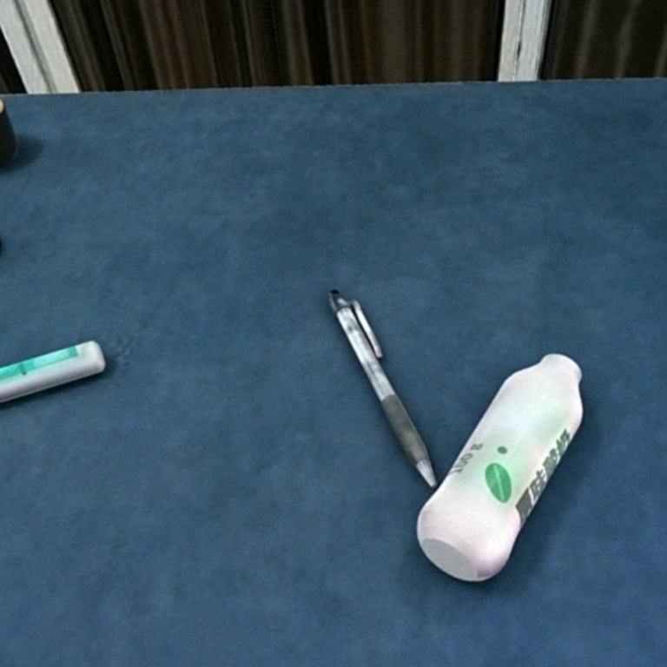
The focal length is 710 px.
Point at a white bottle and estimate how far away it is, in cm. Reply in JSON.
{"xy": [540, 405], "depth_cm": 32.0}
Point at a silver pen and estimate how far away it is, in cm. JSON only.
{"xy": [405, 427], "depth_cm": 35.4}
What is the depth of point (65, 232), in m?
0.499
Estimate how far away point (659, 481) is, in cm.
33.4
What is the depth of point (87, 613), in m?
0.310
